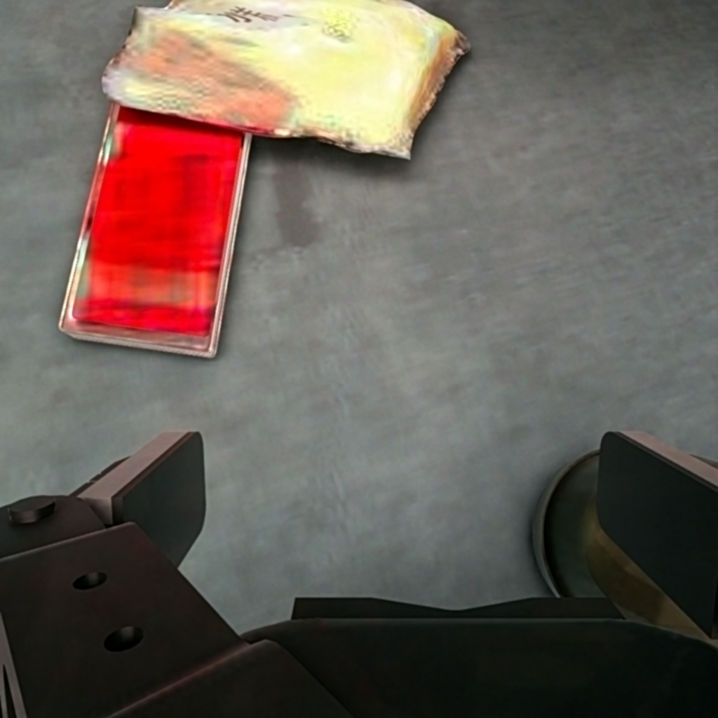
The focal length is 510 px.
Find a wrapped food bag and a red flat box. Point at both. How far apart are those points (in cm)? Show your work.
Wrapped food bag: at (310, 87), depth ≈ 25.7 cm
Red flat box: at (165, 166), depth ≈ 26.5 cm
Offset in the image plane ≈ 8.4 cm
Depth offset = 26.5 - 25.7 = 0.8 cm
Straight-line distance = √(offset in the image plane² + depth offset²) = √(8.4² + 0.8²) = 8.4 cm
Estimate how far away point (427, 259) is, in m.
0.271
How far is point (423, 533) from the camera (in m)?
0.238
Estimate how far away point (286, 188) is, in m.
0.279
